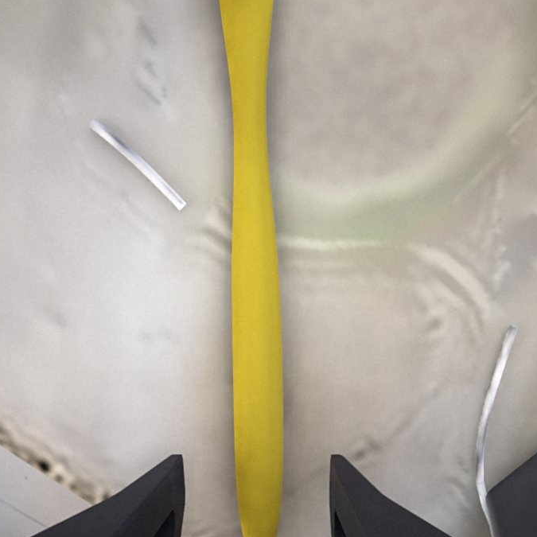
Query: In 3D, how far are the fingertips from the spot at (479, 445) (mm)? Reply in plain English.
Result: 60 mm in a straight line.
Query: lateral offset of the cable tie seen at (496, 373) from the gripper fingers (mm)? Reply in plain English.
Result: About 61 mm right, I think.
Query: If I'm the end effector, what's the offset to the spot at (486, 512) from my fingertips (mm)? Reply in plain English.
Result: I'd say 64 mm right, 19 mm down and 8 mm forward.
Query: Is 130 mm more than the distance from the fingertips to the spot at (511, 344)?
Result: yes
